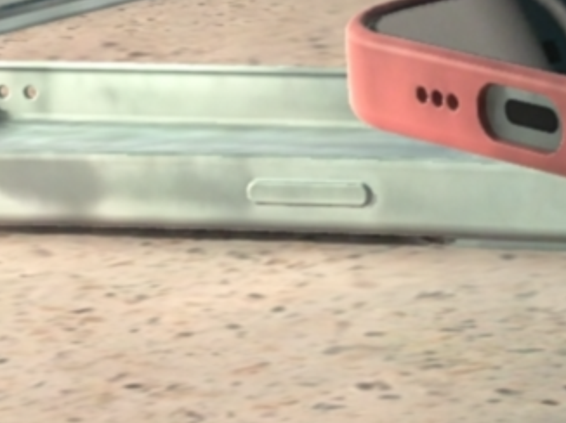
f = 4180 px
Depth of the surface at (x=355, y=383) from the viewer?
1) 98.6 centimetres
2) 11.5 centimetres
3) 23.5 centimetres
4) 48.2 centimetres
4
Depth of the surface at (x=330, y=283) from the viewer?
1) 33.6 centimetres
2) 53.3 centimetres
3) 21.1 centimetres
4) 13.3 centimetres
2
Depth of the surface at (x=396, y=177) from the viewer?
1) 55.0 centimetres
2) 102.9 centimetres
1
